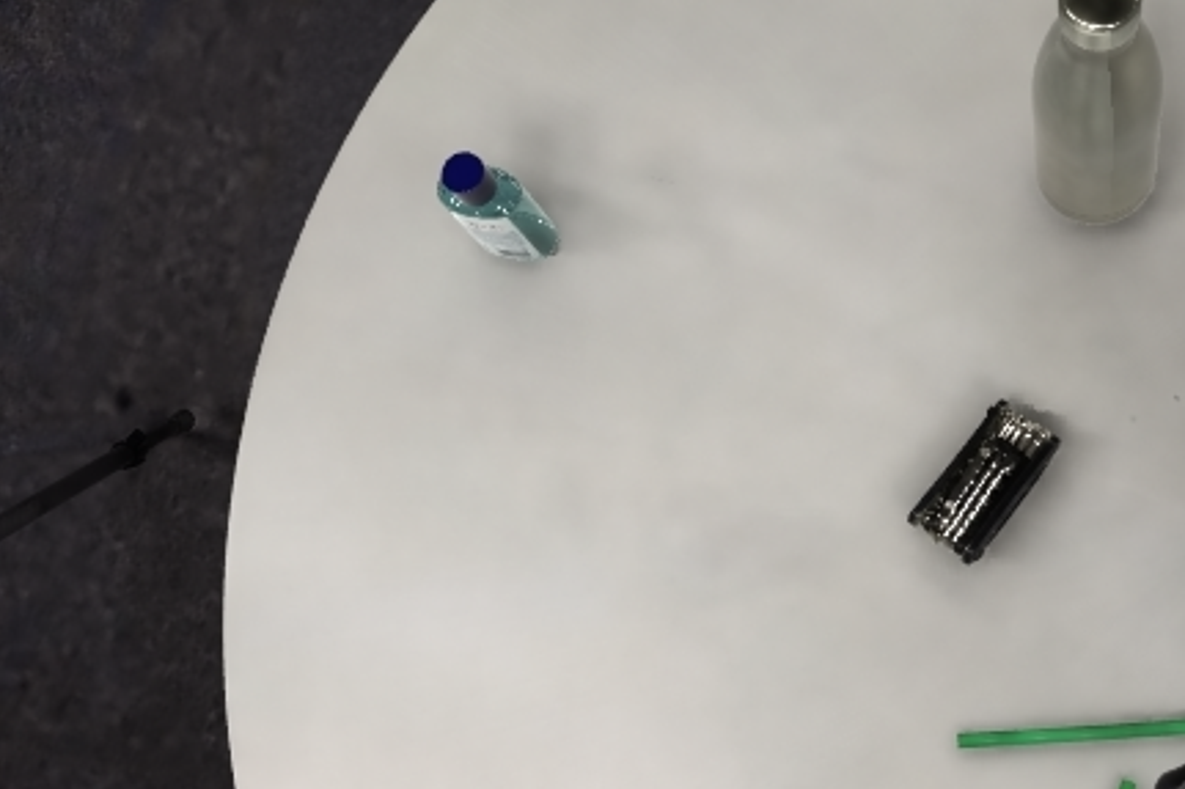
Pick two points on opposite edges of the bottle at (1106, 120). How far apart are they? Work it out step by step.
True span ≈ 6.5 cm
Edges: (1034, 120), (1160, 120)
Span in the image = 1160 − 1034 = 126 px
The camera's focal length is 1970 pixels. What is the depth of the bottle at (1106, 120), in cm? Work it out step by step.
Depth = focal length × true span / span in the image = 1970 × 6.5 / 126 = 101.6 cm
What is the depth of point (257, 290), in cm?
201.0
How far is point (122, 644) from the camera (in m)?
1.922
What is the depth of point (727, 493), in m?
1.139
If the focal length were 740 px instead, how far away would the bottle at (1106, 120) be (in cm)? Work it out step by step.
Depth = focal length × true span / span in the image = 740 × 6.5 / 126 = 38.2 cm
